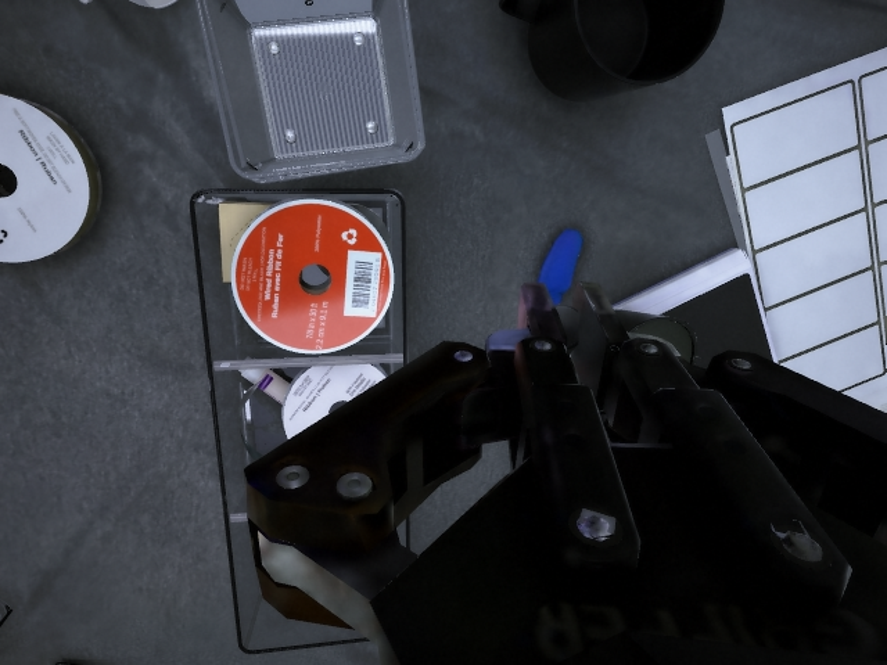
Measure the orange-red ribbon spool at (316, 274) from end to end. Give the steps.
Real span ≈ 9.8 cm
Edge pixels: (231, 274), (393, 274)
Span in pixels = 393 - 231 = 162 px
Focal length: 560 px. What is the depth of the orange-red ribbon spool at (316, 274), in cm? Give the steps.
Distance = focal length × real span / span in pixels = 560 × 9.8 / 162 = 33.9 cm
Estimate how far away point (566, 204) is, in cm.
41.8
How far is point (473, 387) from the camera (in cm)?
11.8
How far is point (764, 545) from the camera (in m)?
0.073
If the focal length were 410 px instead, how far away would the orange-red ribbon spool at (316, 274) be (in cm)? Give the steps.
Distance = focal length × real span / span in pixels = 410 × 9.8 / 162 = 24.8 cm
